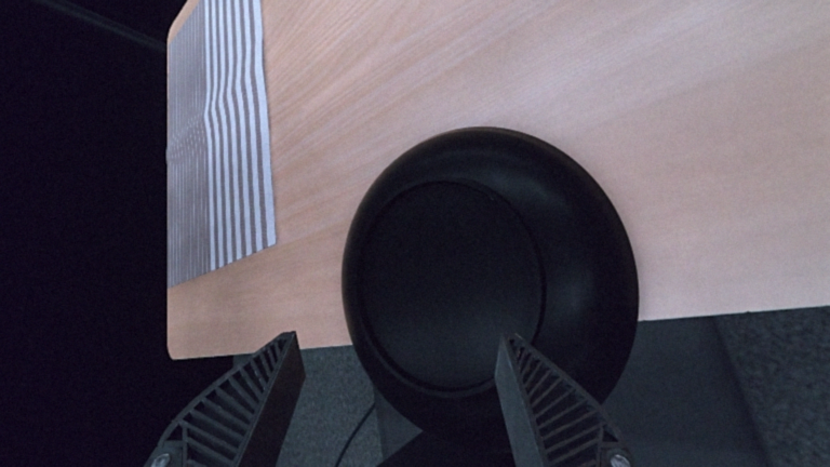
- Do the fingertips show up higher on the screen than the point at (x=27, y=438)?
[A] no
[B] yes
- B
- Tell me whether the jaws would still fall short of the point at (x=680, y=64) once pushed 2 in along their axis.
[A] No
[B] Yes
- B
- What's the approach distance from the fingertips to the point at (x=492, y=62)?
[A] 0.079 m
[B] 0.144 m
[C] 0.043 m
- B
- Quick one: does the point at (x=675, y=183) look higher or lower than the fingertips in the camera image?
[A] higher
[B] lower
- A
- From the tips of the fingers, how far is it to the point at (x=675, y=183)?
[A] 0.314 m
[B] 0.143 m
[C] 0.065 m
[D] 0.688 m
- B
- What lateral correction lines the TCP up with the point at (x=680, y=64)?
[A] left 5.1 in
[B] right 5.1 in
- B
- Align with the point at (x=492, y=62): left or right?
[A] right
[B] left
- A
